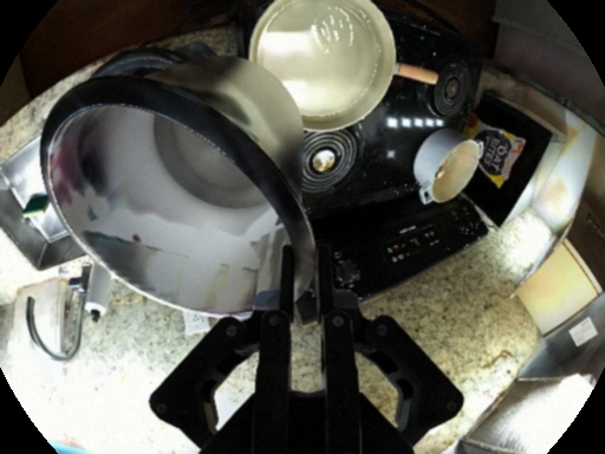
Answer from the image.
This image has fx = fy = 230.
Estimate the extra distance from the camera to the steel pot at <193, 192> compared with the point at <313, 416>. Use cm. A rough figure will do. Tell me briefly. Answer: 22 centimetres.
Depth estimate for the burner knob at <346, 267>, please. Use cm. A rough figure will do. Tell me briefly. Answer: Somewhere near 50 centimetres.
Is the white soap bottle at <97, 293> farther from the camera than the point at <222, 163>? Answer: Yes
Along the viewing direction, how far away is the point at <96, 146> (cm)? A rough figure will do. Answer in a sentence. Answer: That's 12 centimetres.
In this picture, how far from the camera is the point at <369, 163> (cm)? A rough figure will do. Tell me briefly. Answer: Approximately 62 centimetres.
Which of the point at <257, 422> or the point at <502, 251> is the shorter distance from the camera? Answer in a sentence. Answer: The closer one is the point at <257, 422>.
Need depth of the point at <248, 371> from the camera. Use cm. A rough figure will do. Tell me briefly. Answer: 46 centimetres, roughly.
